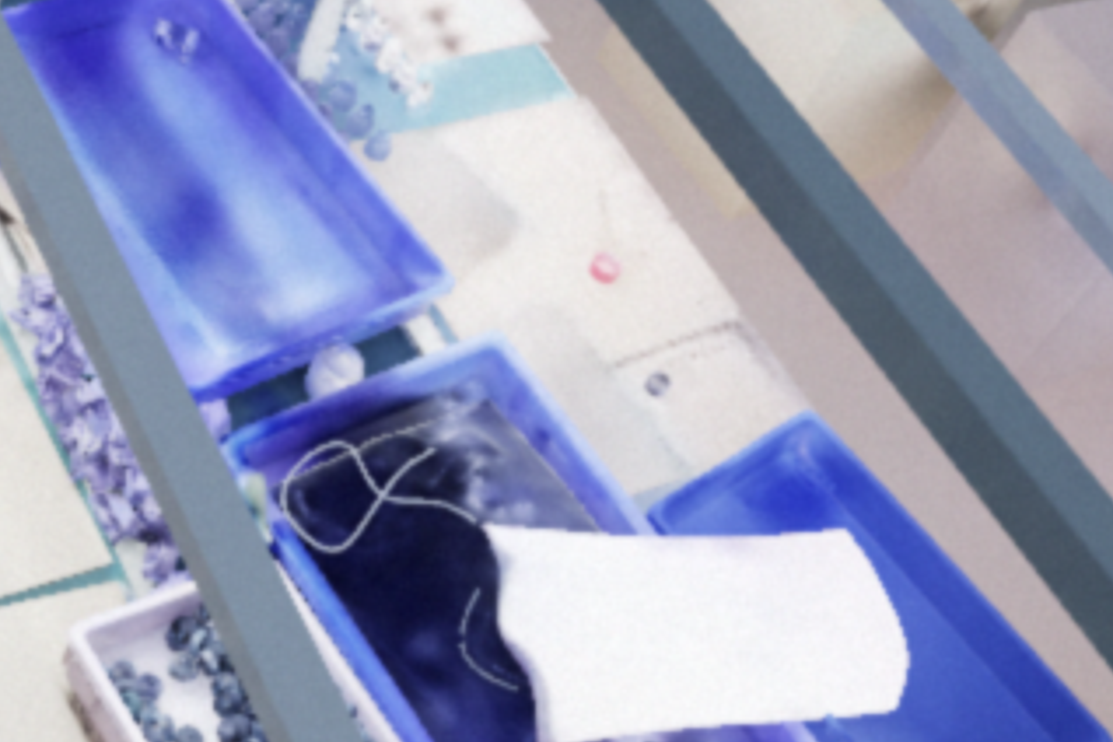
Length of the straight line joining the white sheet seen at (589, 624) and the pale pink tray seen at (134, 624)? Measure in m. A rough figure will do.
Roughly 0.5 m
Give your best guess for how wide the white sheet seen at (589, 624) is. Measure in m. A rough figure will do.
Roughly 0.2 m
